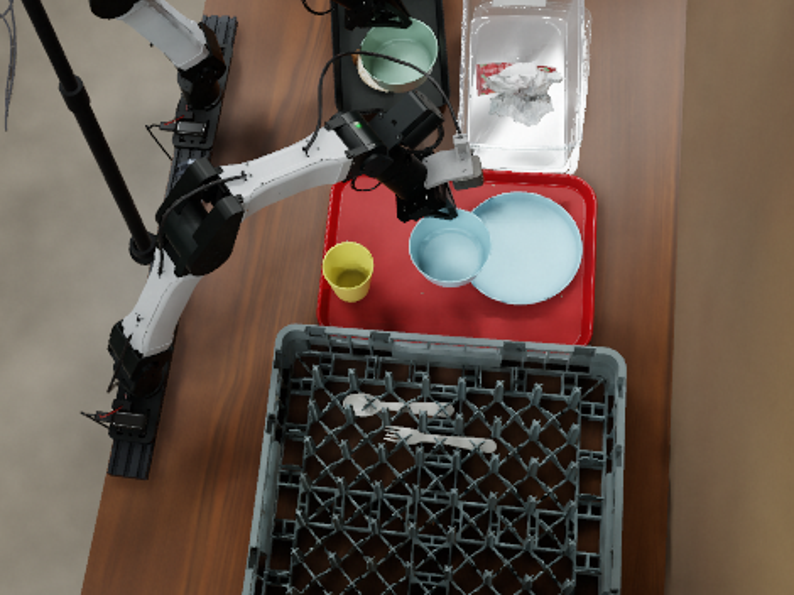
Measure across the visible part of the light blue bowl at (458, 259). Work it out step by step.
Physical size ~ 11.7 cm
Endpoints: (422, 274), (478, 218)
Apparent size = sqrt((478 - 422)**2 + (274 - 218)**2) = 79 px
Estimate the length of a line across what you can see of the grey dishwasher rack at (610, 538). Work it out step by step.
Physical size ~ 50.1 cm
Endpoints: (260, 459), (622, 468)
Apparent size = sqrt((622 - 260)**2 + (468 - 459)**2) = 362 px
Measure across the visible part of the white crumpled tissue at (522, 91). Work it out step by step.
Physical size ~ 11.0 cm
Endpoints: (486, 80), (552, 100)
Apparent size = sqrt((552 - 486)**2 + (100 - 80)**2) = 69 px
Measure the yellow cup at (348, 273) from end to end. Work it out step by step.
Physical size ~ 9.4 cm
Endpoints: (348, 242), (348, 302)
Apparent size = 302 - 242 = 60 px
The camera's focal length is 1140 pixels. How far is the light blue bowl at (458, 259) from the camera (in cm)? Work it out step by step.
Distance = focal length * physical size / apparent size = 1140 * 11.7 / 79 = 168.8 cm
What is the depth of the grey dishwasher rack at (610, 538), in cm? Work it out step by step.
Distance = focal length * physical size / apparent size = 1140 * 50.1 / 362 = 157.8 cm
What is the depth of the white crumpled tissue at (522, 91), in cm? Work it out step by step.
Distance = focal length * physical size / apparent size = 1140 * 11.0 / 69 = 181.7 cm
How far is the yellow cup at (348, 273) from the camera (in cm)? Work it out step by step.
Distance = focal length * physical size / apparent size = 1140 * 9.4 / 60 = 178.6 cm
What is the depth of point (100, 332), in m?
2.65
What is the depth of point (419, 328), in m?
1.73
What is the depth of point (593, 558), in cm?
158.1
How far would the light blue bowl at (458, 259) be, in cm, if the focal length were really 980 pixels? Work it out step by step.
Distance = focal length * physical size / apparent size = 980 * 11.7 / 79 = 145.1 cm
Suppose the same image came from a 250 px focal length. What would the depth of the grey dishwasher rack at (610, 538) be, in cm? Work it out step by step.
Distance = focal length * physical size / apparent size = 250 * 50.1 / 362 = 34.6 cm
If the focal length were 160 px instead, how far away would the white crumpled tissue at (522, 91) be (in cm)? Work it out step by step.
Distance = focal length * physical size / apparent size = 160 * 11.0 / 69 = 25.5 cm
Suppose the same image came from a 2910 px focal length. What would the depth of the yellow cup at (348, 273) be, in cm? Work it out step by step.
Distance = focal length * physical size / apparent size = 2910 * 9.4 / 60 = 455.9 cm
